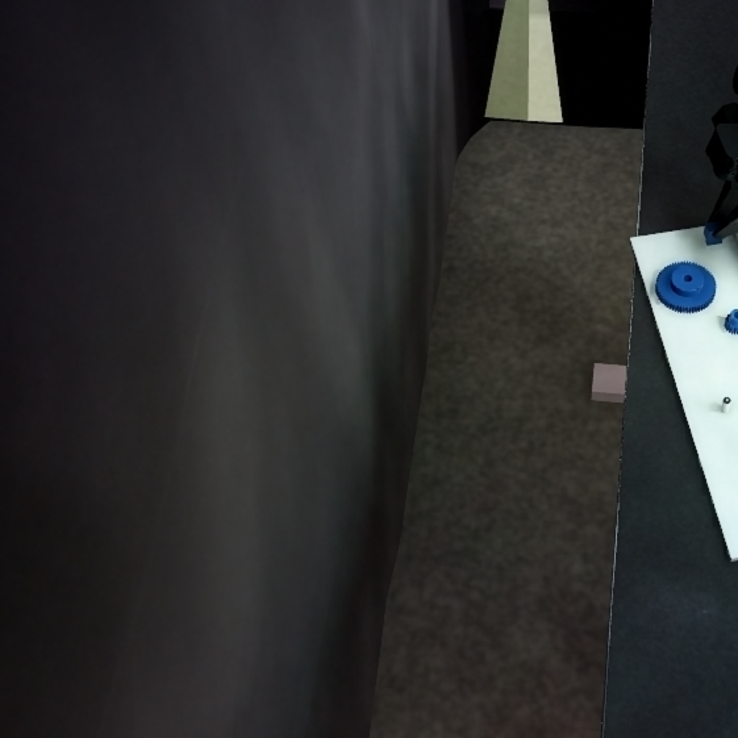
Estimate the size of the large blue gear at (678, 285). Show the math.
Real size ~ 6.2 cm
Opposite edges: (656, 281), (715, 293)
Size in the image = sqrt((715 - 656)**2 + (293 - 281)**2) = 60 px
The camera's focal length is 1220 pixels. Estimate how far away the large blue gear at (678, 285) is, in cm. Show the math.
Distance = focal length * real size / size in the image = 1220 * 6.2 / 60 = 126.1 cm
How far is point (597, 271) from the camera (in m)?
2.394
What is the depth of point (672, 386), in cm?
121.8
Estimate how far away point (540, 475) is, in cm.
214.7
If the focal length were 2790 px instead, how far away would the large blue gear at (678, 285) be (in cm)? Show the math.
Distance = focal length * real size / size in the image = 2790 * 6.2 / 60 = 288.3 cm
